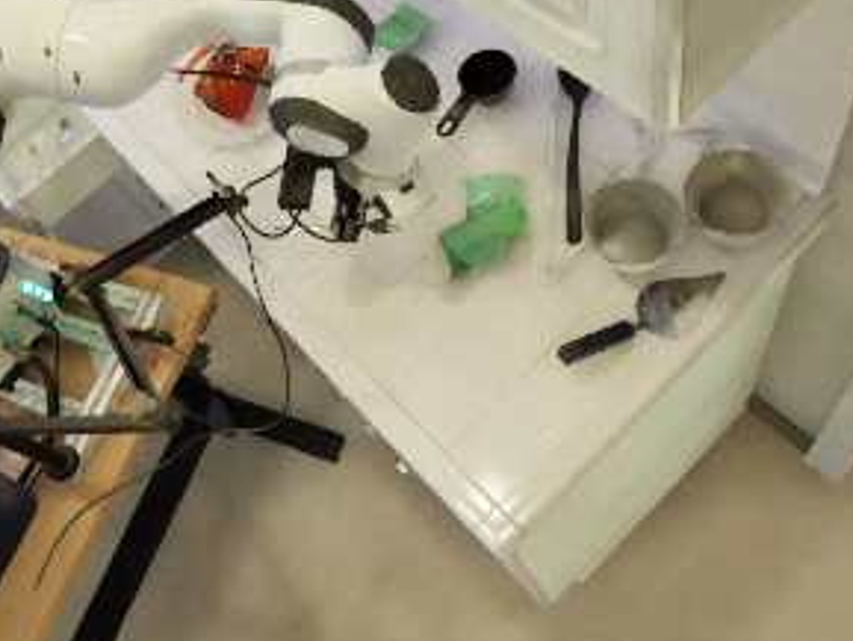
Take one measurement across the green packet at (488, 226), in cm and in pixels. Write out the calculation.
Real size ≈ 12.7 cm
Edges: (437, 230), (527, 224)
Apparent size = √((527 − 437)² + (230 − 224)²) = 90 px
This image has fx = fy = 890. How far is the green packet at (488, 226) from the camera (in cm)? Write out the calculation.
Depth = focal length × real size / apparent size = 890 × 12.7 / 90 = 125.6 cm
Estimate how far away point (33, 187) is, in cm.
161.9
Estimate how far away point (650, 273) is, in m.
1.17
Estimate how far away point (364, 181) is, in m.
1.03
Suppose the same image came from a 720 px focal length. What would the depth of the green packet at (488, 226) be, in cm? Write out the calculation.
Depth = focal length × real size / apparent size = 720 × 12.7 / 90 = 101.6 cm
